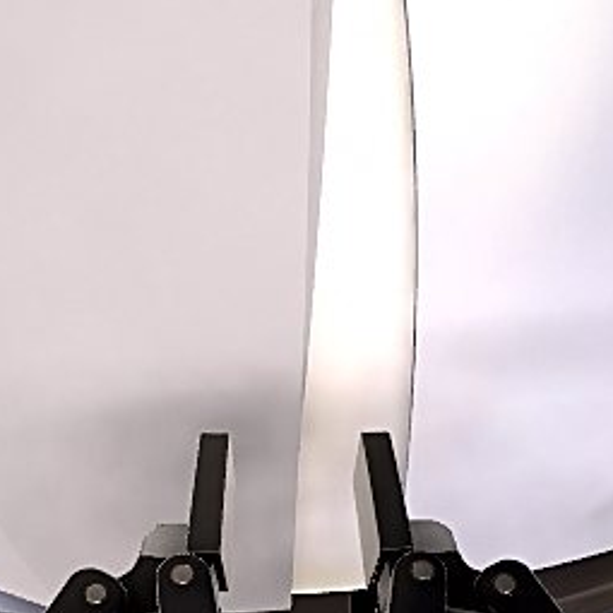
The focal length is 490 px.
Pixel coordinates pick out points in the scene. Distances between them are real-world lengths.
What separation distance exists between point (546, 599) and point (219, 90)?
14.9 cm

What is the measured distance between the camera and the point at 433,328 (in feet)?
0.58

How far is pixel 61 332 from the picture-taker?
0.521ft

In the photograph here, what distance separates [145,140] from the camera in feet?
0.43

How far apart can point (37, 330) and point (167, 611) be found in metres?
0.11

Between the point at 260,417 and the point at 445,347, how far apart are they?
78 mm

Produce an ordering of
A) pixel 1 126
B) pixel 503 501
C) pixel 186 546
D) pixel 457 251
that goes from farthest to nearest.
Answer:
pixel 503 501
pixel 457 251
pixel 1 126
pixel 186 546

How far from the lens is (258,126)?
133 mm

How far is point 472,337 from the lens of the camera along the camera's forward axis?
0.586 feet

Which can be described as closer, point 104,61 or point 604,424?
point 104,61

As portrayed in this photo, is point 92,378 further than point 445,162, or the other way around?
point 92,378

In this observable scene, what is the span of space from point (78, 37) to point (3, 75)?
25 millimetres

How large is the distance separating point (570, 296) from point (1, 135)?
202mm

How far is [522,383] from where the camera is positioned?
19.3cm

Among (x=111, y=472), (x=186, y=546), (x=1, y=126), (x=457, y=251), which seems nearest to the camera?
(x=186, y=546)

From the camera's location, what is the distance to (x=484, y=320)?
17.5 cm

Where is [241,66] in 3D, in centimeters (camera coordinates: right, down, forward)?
(-1.7, -6.6, 12.3)

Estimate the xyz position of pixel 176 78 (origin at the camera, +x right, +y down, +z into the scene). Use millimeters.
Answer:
(-35, -63, 122)

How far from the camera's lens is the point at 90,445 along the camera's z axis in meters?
0.19

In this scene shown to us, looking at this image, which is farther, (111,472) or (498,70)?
(111,472)

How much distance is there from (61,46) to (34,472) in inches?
7.15

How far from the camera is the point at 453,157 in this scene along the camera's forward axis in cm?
14.1

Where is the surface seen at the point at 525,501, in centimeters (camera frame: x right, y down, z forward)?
(12.4, 10.7, 24.3)
